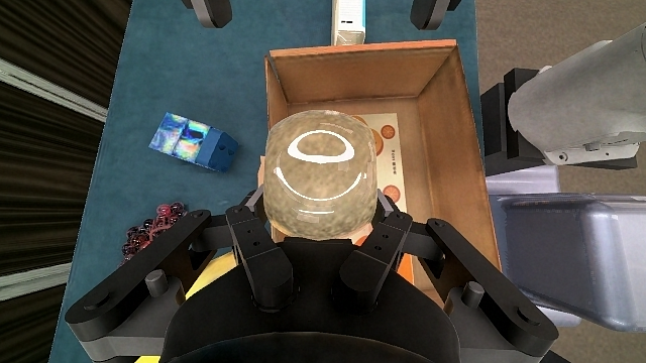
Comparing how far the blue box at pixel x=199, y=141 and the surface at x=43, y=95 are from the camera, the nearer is the blue box at pixel x=199, y=141.
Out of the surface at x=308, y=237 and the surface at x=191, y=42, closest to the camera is the surface at x=308, y=237.
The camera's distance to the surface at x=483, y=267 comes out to 7.4 cm.
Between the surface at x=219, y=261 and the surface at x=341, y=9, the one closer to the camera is the surface at x=219, y=261.
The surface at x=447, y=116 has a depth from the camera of 29.0 cm.
